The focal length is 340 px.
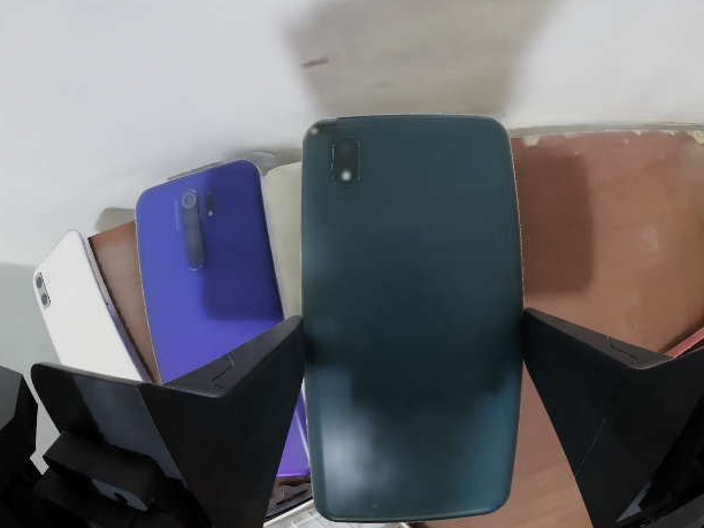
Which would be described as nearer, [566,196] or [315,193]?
[315,193]

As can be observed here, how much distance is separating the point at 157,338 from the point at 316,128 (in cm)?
12.9

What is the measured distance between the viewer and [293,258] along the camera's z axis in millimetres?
150

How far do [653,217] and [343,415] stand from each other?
0.210 metres

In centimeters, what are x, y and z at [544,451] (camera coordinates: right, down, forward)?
(10.5, 10.4, 14.8)

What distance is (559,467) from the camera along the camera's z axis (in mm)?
147

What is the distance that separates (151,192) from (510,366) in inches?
7.15

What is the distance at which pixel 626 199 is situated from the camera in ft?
0.505

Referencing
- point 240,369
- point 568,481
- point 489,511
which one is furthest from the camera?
point 568,481

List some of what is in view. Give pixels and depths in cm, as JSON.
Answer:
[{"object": "white phone", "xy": [74, 293], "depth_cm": 16.0}, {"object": "teal phone", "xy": [392, 421], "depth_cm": 9.8}]

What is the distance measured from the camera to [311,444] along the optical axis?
0.100m

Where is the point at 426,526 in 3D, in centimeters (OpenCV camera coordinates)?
(4.0, 14.7, 15.0)

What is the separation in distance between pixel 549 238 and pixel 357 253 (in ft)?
0.372

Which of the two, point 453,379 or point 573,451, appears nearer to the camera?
point 573,451

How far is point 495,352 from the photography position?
9.8 centimetres

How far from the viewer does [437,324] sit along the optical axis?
3.92 inches

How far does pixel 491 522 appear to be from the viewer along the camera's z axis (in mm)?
147

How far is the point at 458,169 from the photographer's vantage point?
0.336 feet
